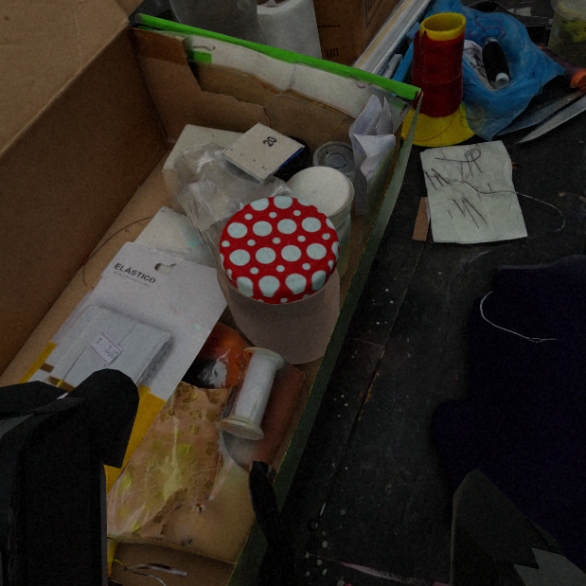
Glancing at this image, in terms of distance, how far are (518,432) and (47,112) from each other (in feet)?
1.060

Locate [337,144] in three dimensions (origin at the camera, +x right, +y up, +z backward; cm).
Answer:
(3.0, 10.0, -32.2)

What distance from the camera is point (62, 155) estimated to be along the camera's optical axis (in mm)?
297

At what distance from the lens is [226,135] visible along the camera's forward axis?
0.333m

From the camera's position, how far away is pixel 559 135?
0.401m

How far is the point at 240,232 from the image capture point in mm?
241

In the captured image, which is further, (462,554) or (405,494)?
(405,494)

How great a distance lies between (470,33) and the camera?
1.525ft

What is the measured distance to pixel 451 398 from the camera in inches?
11.40

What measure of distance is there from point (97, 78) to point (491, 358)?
304 mm

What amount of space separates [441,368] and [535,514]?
9.2cm

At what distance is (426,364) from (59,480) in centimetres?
26.7

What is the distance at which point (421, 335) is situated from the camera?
1.041ft

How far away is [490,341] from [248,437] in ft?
0.526

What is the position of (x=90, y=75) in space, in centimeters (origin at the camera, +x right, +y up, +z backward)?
(-12.7, 13.6, -29.9)

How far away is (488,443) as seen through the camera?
0.867ft

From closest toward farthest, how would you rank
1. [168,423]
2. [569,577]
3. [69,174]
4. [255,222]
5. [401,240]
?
[569,577], [255,222], [168,423], [69,174], [401,240]

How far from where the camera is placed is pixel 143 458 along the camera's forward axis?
0.258 metres

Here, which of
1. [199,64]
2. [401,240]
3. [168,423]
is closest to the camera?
[168,423]

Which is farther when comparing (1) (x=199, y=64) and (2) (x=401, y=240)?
(2) (x=401, y=240)

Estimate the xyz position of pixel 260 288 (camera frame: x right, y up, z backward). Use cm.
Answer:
(-1.5, 0.2, -22.3)

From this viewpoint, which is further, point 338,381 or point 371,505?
point 338,381

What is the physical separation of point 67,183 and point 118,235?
59mm
